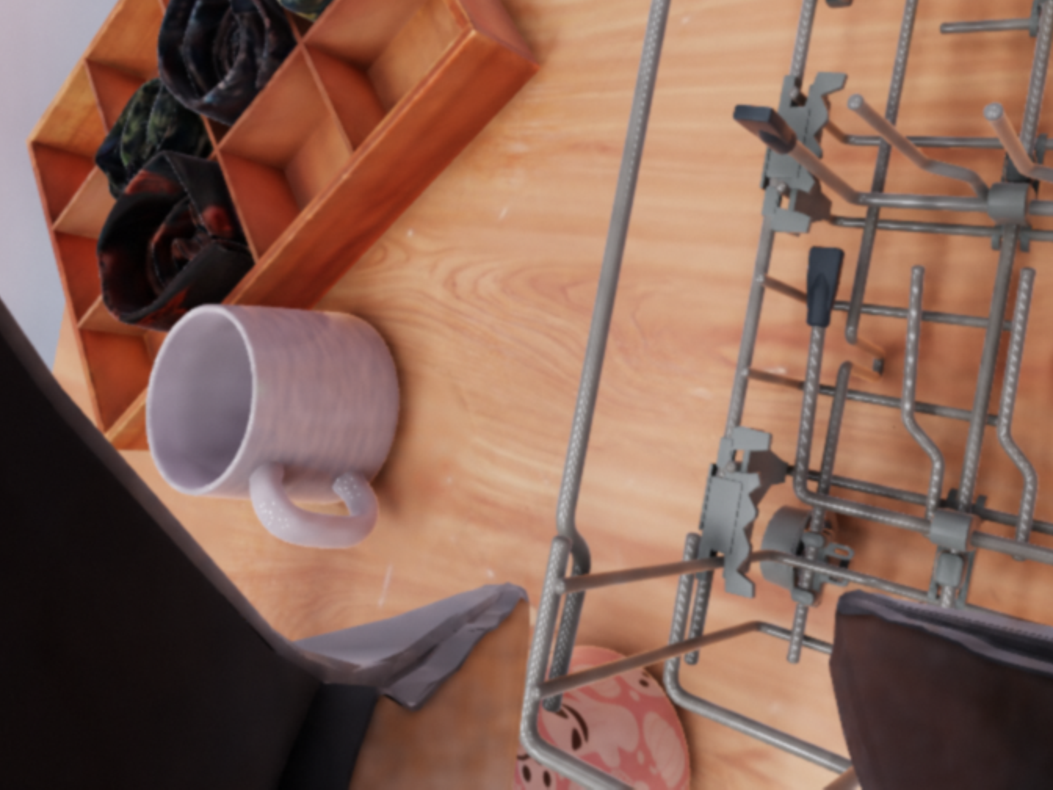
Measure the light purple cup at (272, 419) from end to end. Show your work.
Physical span: about 12.4 cm
Edge pixels: (147, 394), (391, 443)
Span in the image = sqrt((391 - 147)^2 + (443 - 394)^2) = 249 px
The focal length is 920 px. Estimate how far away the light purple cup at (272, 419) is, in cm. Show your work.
Depth = focal length * physical span / span in the image = 920 * 12.4 / 249 = 45.8 cm
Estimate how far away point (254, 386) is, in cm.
41.3
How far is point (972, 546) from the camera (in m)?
0.275
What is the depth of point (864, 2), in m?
0.361
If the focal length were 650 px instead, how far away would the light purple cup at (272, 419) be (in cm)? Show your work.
Depth = focal length * physical span / span in the image = 650 * 12.4 / 249 = 32.4 cm
